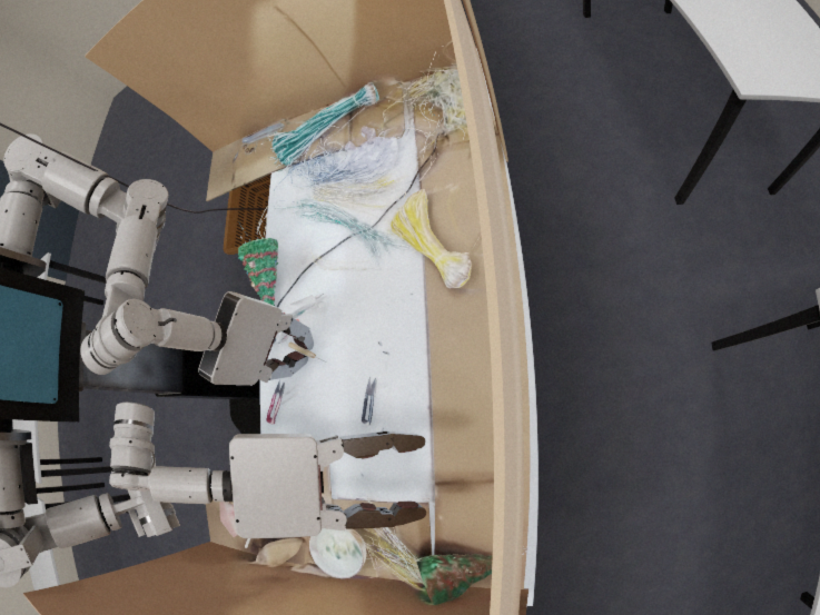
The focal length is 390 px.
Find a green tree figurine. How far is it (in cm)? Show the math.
Pixel: (262, 269)
Edges: (258, 238), (258, 293)
Apparent span = 293 − 238 = 55 px
Physical span ≈ 12.9 cm
Distance = focal length × physical span ÷ apparent span = 390 × 12.9 ÷ 55 = 91.5 cm
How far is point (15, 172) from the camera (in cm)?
52.2
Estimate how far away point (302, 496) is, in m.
0.519
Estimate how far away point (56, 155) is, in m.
0.548
